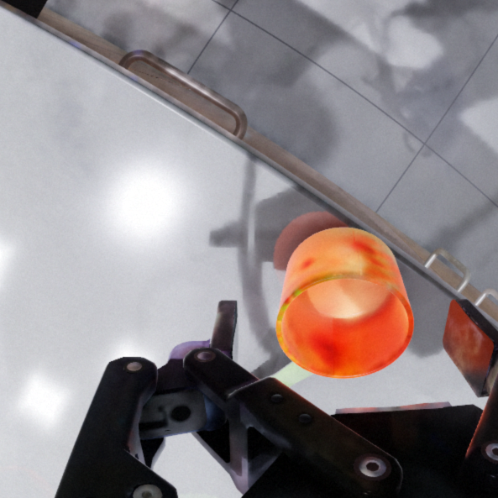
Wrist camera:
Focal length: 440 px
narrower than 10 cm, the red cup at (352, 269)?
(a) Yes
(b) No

a

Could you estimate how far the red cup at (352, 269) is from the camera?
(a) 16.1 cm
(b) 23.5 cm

a

